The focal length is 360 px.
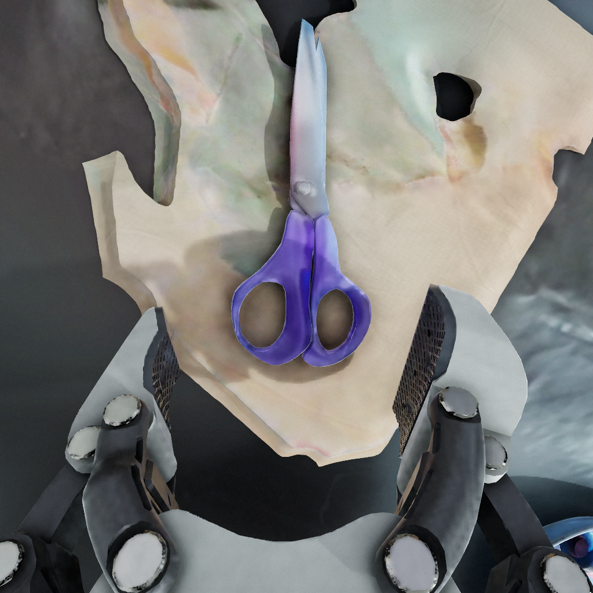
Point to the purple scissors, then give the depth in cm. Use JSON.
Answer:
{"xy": [317, 237], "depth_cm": 13.5}

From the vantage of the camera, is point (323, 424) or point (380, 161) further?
point (323, 424)

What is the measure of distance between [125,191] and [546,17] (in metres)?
0.16

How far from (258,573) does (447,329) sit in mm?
63

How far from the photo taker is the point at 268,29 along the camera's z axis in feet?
0.41

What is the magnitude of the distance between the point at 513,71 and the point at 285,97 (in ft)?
0.26

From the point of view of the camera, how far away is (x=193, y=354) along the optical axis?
0.496 ft

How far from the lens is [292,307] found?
142mm

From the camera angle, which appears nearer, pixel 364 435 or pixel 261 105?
pixel 261 105

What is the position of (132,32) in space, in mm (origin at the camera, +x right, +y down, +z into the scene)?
(-55, -89, 122)

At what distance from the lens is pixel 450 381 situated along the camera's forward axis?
0.278 feet

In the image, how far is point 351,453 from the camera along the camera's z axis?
0.17 m

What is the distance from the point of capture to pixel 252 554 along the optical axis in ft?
0.20

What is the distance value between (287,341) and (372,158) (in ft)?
0.25

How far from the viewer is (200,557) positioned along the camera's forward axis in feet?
0.20

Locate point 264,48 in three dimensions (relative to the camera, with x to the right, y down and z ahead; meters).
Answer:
(-0.011, -0.086, 0.125)

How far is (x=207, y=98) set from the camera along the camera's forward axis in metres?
0.13
